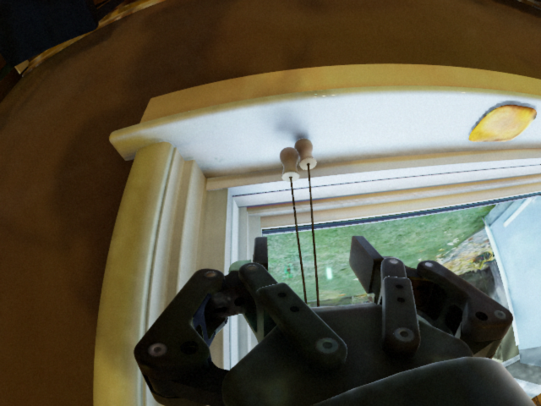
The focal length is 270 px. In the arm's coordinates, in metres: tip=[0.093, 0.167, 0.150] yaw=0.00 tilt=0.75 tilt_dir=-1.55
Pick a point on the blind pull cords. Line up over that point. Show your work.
Blind pull cords: pixel (291, 161)
Spot straight below the gripper: (292, 118)
Gap right in the image ~ -0.001 m
Gap up in the image ~ -0.024 m
Image right, in the arm's axes = (cos(yaw), sin(yaw)) = (cos(0.00), sin(0.00)) = (1.000, 0.000)
Image up, in the arm's axes = (-sin(yaw), cos(yaw)) = (0.000, 1.000)
Move = gap right * image right + gap up * image up = -0.001 * (1.000, 0.000) + (-0.024) * (0.000, 1.000) = (-0.001, -0.024) m
New position = tip + move = (0.093, 0.167) + (-0.001, -0.024) = (0.092, 0.143) m
Distance to move = sqrt((-0.001)**2 + (-0.024)**2) = 0.024 m
Lined up already (within 0.02 m)? 0.024 >= 0.02, so no
